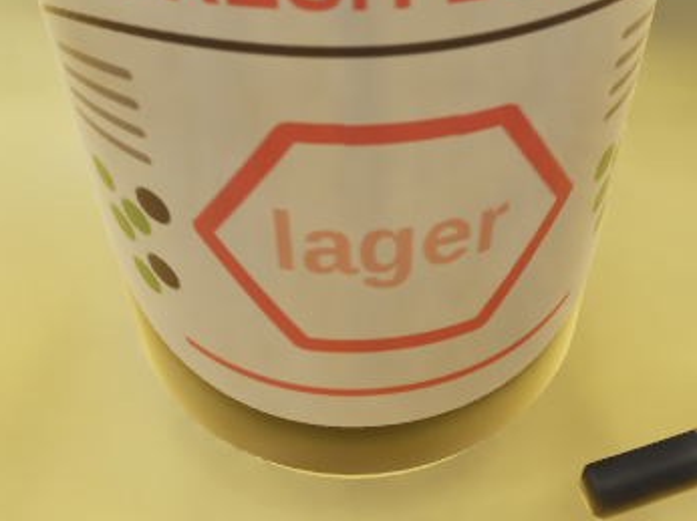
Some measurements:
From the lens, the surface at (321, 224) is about 9 centimeters away.
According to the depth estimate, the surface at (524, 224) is 10 centimeters from the camera.
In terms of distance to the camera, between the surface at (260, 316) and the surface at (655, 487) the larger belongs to the surface at (655, 487).
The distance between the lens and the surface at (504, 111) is 9 centimeters.
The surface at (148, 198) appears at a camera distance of 10 centimeters.
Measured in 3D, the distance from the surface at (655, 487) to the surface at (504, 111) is 7 centimeters.
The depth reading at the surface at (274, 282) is 10 centimeters.
